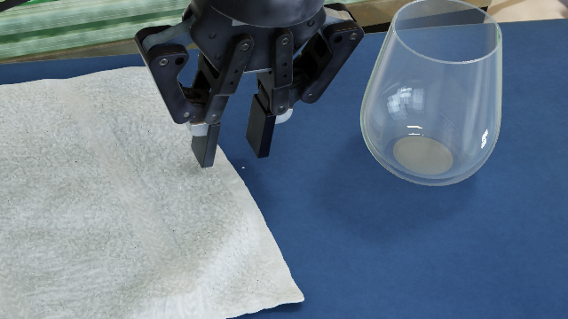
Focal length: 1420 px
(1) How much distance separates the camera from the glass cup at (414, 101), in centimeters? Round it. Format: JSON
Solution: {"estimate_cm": 85}
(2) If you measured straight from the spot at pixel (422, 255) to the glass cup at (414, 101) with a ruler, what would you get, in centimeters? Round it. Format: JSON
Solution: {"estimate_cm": 9}
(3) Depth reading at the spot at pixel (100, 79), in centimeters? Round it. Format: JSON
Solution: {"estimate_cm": 94}
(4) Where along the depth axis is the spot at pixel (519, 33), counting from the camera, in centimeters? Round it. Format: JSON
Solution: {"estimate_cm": 107}
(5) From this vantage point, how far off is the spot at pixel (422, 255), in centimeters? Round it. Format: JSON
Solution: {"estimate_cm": 86}
